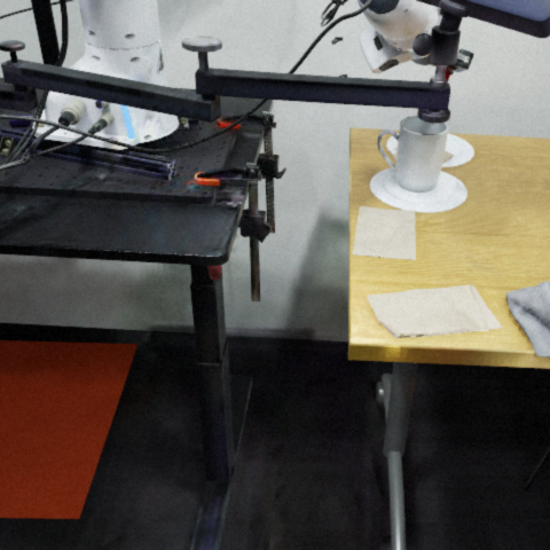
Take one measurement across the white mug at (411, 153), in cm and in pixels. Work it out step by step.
Physical span: about 12.3 cm
Edges: (378, 147), (443, 159)
Span in pixels = sqrt((443 - 378)^2 + (159 - 147)^2) = 66 px
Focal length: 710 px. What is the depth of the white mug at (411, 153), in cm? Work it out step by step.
Depth = focal length * physical span / span in pixels = 710 * 12.3 / 66 = 132.3 cm
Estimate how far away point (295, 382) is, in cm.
202.2
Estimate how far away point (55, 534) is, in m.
1.579
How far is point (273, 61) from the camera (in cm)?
168.3
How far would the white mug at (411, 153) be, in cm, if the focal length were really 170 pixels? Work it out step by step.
Depth = focal length * physical span / span in pixels = 170 * 12.3 / 66 = 31.7 cm
